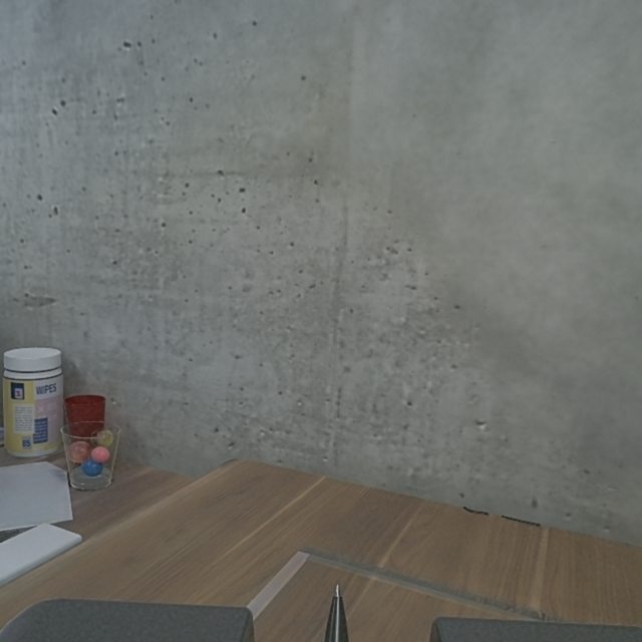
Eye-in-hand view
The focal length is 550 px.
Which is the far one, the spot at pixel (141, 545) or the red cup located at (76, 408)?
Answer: red cup located at (76, 408)
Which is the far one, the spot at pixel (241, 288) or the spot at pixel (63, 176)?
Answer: spot at pixel (63, 176)
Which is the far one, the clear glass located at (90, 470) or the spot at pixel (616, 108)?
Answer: clear glass located at (90, 470)
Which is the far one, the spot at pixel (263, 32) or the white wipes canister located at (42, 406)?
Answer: white wipes canister located at (42, 406)
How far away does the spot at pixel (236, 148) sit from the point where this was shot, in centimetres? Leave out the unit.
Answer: 96
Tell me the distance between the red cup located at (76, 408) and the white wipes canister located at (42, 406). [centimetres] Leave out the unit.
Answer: 12
